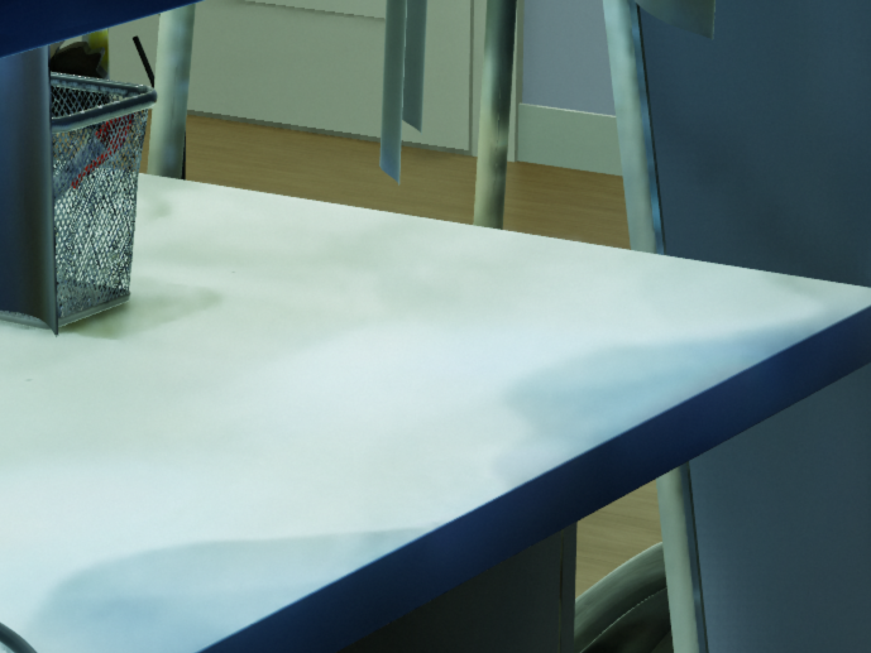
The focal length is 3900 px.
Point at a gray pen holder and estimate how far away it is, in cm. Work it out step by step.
Pixel: (71, 301)
Endpoints: (103, 79), (110, 307)
Apparent size = √((110 − 103)² + (307 − 79)²) = 228 px
Real size ≈ 11.6 cm
Distance = focal length × real size / apparent size = 3900 × 11.6 / 228 = 198.4 cm
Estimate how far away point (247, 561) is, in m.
1.60
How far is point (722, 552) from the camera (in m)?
2.32
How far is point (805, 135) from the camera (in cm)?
239.5
